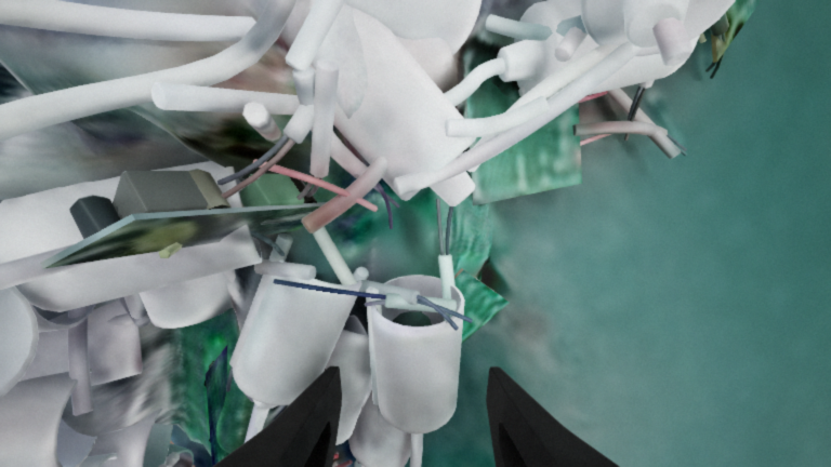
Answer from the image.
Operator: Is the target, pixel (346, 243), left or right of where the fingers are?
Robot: left
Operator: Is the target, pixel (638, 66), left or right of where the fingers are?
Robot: right
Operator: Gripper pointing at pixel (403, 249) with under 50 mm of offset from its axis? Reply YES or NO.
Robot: YES
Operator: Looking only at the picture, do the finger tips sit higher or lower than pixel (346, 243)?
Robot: lower
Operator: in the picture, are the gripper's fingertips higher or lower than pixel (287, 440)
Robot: higher
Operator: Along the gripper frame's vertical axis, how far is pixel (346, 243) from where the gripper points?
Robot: 42 mm up
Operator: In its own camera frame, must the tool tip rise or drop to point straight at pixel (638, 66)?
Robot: up
